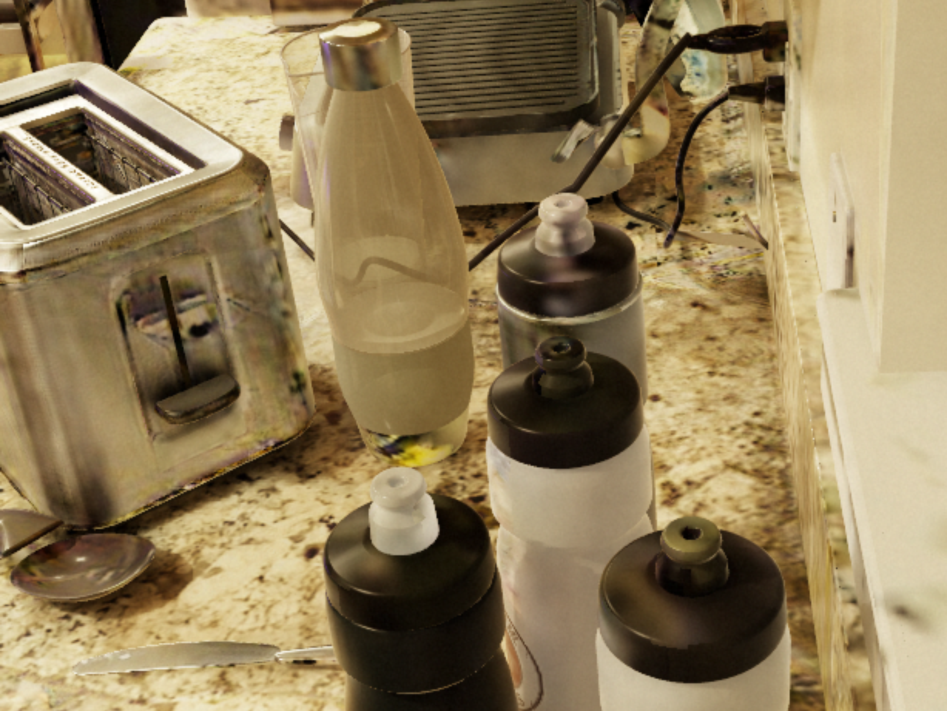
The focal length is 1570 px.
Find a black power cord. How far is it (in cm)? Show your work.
Pixel: (744, 37)
Endpoints: (692, 41), (788, 41)
Apparent span = 788 - 692 = 96 px
Physical span ≈ 6.4 cm
Distance = focal length · physical span / apparent span = 1570 · 6.4 / 96 = 104.7 cm
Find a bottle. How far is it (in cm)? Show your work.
Pixel: (409, 249)
Endpoints: (317, 285), (468, 266)
Apparent span = √((468 - 317)² + (285 - 266)²) = 152 px
Physical span ≈ 9.0 cm
Distance = focal length · physical span / apparent span = 1570 · 9.0 / 152 = 93.0 cm
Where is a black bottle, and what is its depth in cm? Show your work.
Pixel: (444, 688)
Endpoints: (344, 700), (511, 676)
Apparent span = √((511 - 344)² + (700 - 676)²) = 169 px
Physical span ≈ 6.9 cm
Distance = focal length · physical span / apparent span = 1570 · 6.9 / 169 = 64.1 cm
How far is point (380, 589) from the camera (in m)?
0.589
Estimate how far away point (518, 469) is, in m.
0.653
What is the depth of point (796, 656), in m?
0.826
